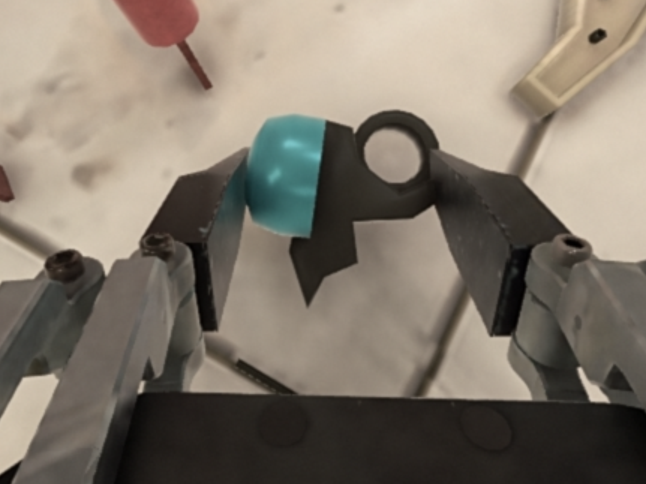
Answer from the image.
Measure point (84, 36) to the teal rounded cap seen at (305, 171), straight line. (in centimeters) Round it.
13 centimeters
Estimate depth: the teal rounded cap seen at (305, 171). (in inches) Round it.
4 inches
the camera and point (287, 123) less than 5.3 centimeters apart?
no
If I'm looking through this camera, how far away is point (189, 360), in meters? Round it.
0.08 meters
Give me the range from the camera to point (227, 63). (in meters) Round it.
0.16 meters
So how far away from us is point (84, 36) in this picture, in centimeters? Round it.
16 centimeters
